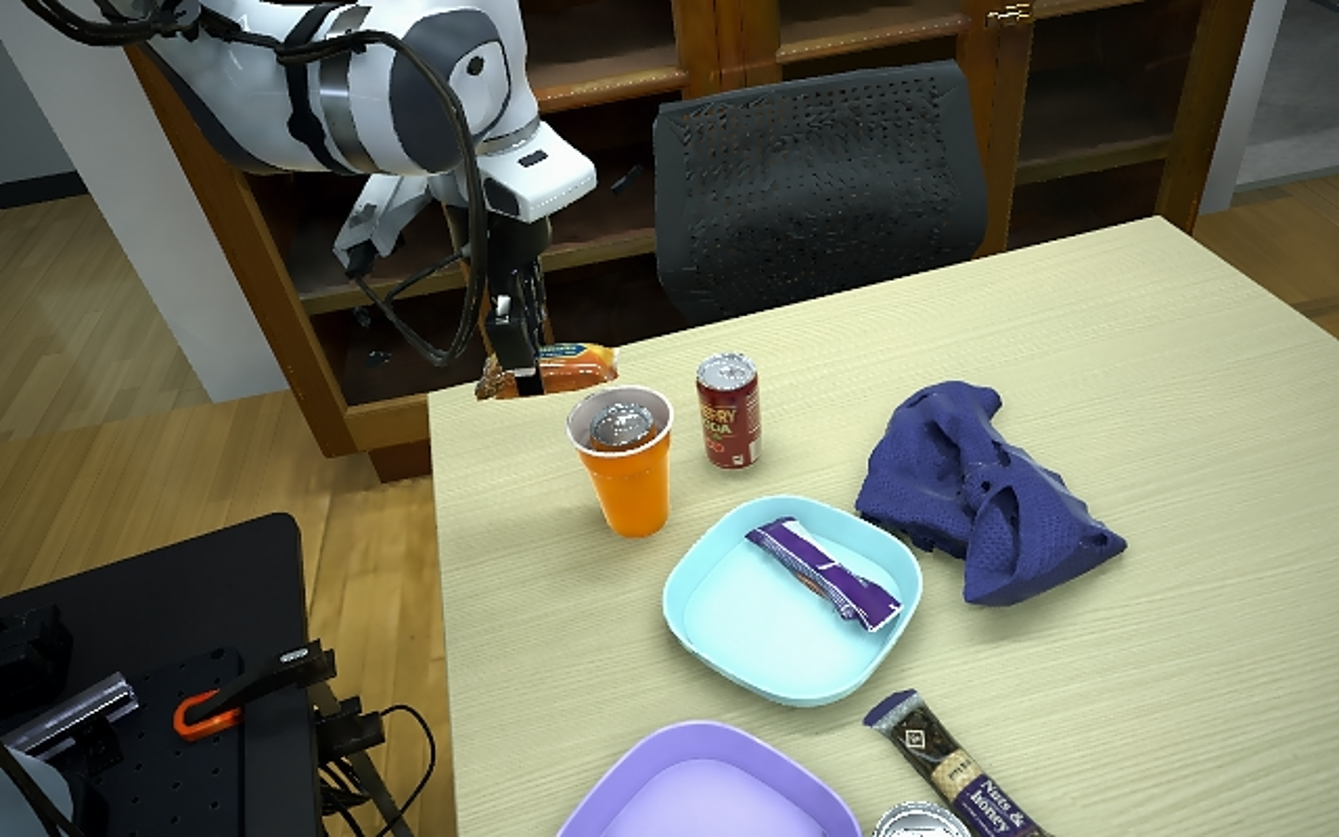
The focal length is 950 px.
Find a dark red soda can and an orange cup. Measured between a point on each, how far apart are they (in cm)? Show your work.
Dark red soda can: pixel (743, 448), depth ≈ 88.2 cm
Orange cup: pixel (630, 488), depth ≈ 80.3 cm
Gap across the image ≈ 10.7 cm
Depth gap = 88.2 − 80.3 = 7.9 cm
Straight-line distance = √(gap across the image² + depth gap²) = √(10.7² + 7.9²) = 13.3 cm
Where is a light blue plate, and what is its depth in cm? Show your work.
Position in the image: (808, 649)
Opposite edges: (692, 548), (893, 648)
Span in the image = √((893 − 692)² + (648 − 548)²) = 225 px
Physical span ≈ 18.7 cm
Distance from the camera = focal length × physical span / span in the image = 950 × 18.7 / 225 = 79.0 cm
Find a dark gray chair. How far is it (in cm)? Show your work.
Position in the image: (693, 300)
Opposite edges: (655, 219), (981, 160)
Span in the image = √((981 − 655)² + (219 − 160)²) = 331 px
Physical span ≈ 44.6 cm
Distance from the camera = focal length × physical span / span in the image = 950 × 44.6 / 331 = 128.0 cm
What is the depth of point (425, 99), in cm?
52.5
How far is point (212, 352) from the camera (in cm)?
226.1
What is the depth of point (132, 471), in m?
2.184
